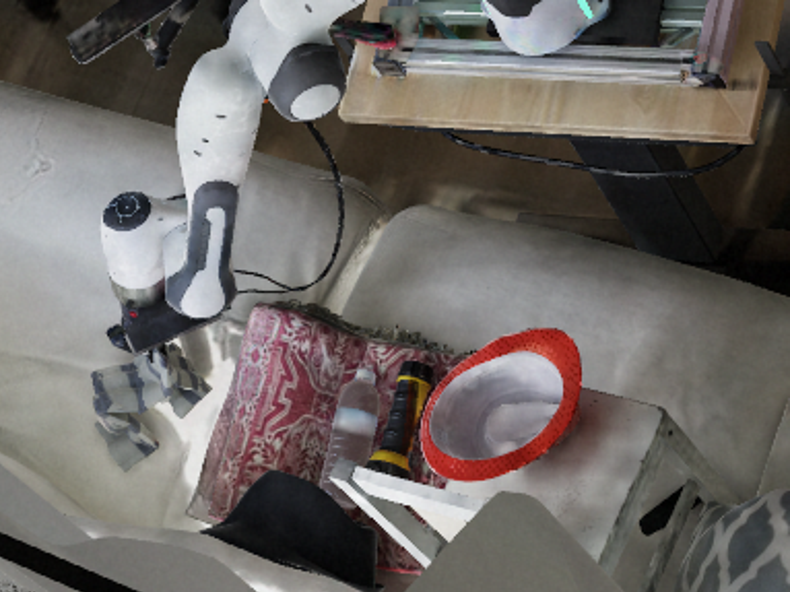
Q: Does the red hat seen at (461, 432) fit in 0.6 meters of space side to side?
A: yes
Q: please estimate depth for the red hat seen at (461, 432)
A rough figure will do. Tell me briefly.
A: Approximately 4.1 meters.
